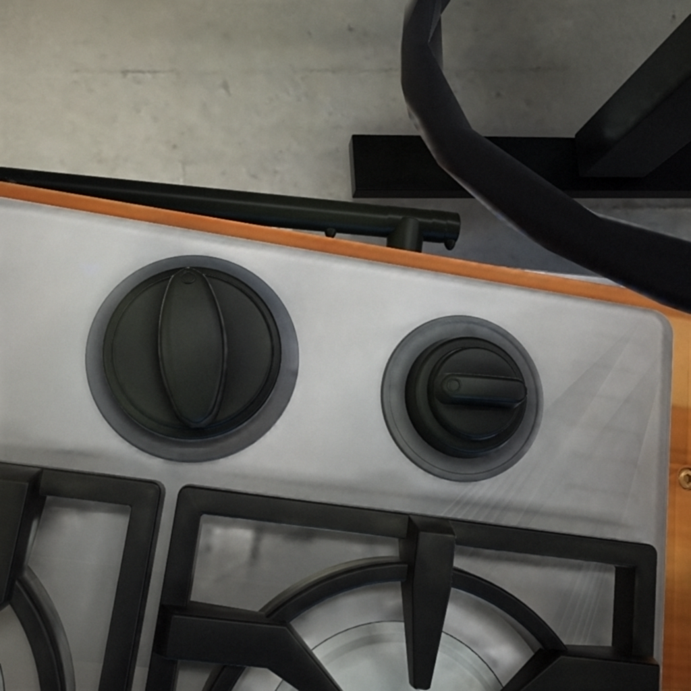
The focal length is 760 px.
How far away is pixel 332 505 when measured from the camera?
206 millimetres

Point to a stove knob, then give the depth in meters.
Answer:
(169, 332), 0.195 meters

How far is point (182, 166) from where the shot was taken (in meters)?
0.842

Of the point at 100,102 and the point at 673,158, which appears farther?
the point at 673,158

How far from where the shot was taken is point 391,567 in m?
0.201

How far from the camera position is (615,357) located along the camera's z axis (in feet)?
0.783

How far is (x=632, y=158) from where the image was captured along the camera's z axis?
0.836 metres

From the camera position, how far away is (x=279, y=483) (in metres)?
0.215

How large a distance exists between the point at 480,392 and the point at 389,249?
66 millimetres

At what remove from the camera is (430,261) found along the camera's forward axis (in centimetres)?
25.1

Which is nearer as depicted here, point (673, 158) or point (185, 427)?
point (185, 427)

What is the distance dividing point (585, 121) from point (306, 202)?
28.86 inches

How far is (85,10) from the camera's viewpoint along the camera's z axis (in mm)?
858

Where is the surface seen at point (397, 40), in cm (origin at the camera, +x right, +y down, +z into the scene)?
(6.3, -36.9, 91.6)

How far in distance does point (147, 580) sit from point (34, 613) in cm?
2.8

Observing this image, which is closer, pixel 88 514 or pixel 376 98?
pixel 88 514

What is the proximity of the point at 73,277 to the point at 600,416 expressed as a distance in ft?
0.533

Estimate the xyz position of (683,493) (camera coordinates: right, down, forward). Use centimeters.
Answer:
(11.1, 4.9, 24.9)
